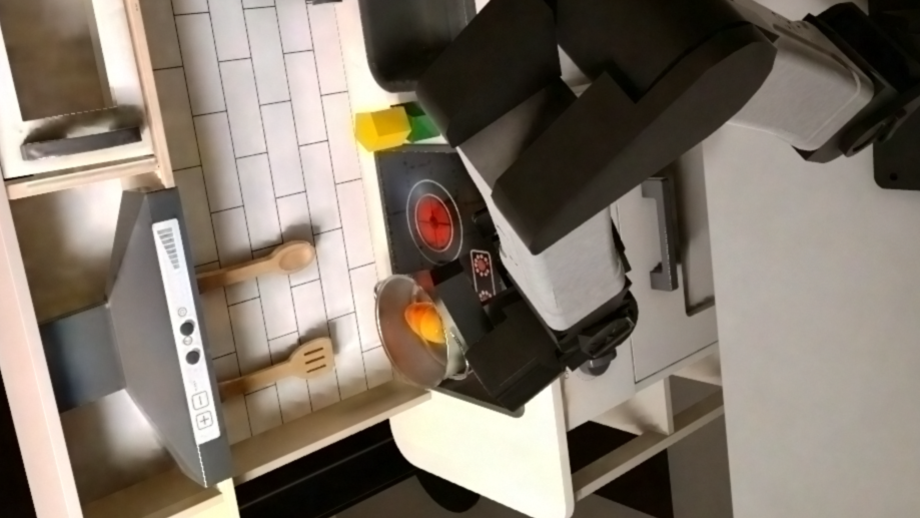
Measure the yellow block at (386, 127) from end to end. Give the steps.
Physical size ≈ 5.3 cm
Endpoints: (355, 134), (409, 123)
Apparent size = √((409 - 355)² + (134 - 123)²) = 55 px
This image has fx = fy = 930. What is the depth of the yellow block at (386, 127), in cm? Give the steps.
Depth = focal length · physical size / apparent size = 930 · 5.3 / 55 = 89.6 cm
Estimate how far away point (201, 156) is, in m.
0.93
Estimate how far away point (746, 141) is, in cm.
79.6
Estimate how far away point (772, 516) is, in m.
0.87
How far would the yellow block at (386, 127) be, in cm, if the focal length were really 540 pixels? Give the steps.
Depth = focal length · physical size / apparent size = 540 · 5.3 / 55 = 52.0 cm
